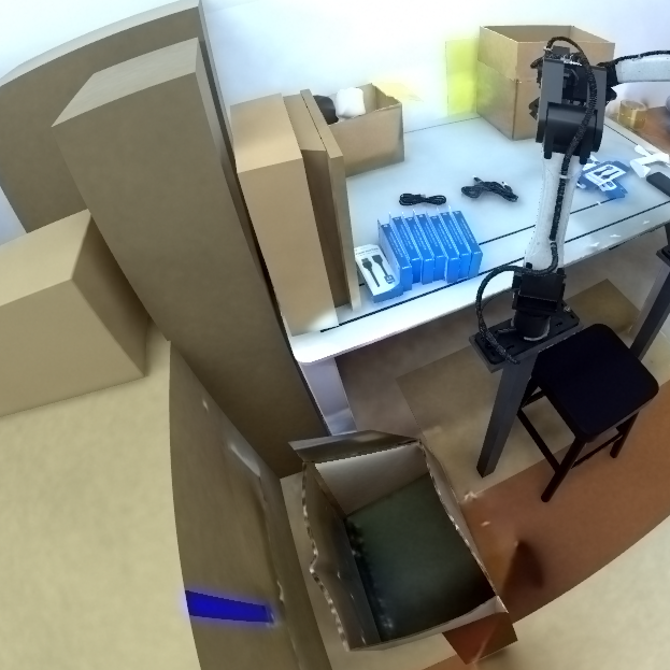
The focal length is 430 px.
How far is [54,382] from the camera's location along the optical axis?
72.2 centimetres

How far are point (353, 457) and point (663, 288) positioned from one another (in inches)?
35.98

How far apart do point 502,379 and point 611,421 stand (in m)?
0.329

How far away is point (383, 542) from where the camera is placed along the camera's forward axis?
124.2 centimetres

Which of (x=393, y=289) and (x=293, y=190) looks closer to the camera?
(x=293, y=190)

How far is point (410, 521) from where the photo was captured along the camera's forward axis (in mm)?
1268

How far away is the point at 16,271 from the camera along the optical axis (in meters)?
0.614

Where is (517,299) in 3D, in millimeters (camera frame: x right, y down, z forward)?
(303, -55, 674)

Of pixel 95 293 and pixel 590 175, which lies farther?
pixel 590 175

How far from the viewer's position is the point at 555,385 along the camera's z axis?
38.57 inches

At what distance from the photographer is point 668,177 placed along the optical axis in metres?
0.940

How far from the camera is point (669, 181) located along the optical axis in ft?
3.051

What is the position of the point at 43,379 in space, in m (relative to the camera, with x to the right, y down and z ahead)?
(-0.562, 0.104, 0.708)

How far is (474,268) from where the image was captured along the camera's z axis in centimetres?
83.2

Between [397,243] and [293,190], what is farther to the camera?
[397,243]

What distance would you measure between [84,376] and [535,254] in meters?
0.817

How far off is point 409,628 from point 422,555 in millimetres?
237
